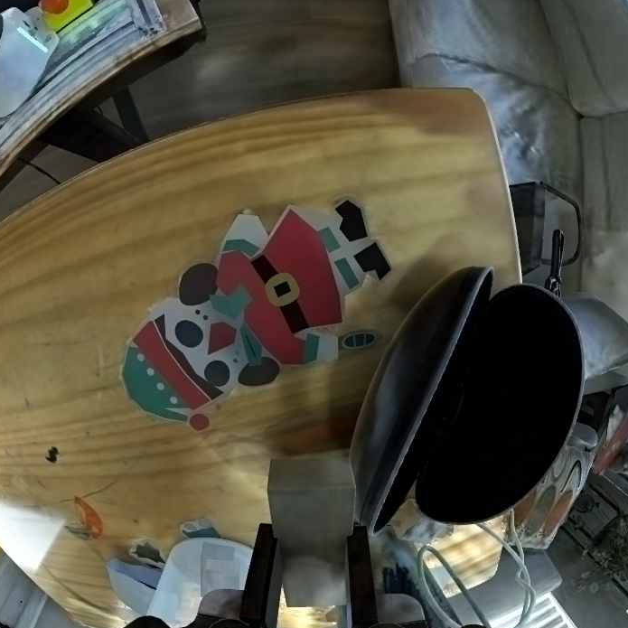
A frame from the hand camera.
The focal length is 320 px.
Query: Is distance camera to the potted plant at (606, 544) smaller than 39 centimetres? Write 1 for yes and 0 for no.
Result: 0
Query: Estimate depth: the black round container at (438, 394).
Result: roughly 17.3 centimetres
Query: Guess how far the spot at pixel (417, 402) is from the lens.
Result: roughly 11.2 centimetres
